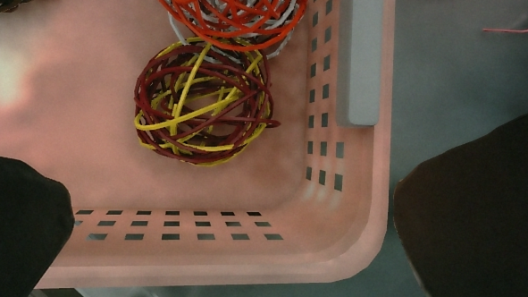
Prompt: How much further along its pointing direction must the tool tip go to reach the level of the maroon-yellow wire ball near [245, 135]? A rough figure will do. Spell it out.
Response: ten centimetres

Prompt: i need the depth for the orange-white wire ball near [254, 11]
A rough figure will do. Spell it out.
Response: sixteen centimetres

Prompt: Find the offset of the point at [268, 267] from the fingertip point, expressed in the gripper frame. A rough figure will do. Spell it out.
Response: one centimetre to the right / seven centimetres down / four centimetres forward

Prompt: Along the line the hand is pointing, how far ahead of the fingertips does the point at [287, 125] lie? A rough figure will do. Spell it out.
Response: fourteen centimetres

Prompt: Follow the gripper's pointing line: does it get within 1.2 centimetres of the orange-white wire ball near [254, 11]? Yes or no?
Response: no

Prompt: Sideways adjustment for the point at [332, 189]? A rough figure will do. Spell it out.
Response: four centimetres to the right

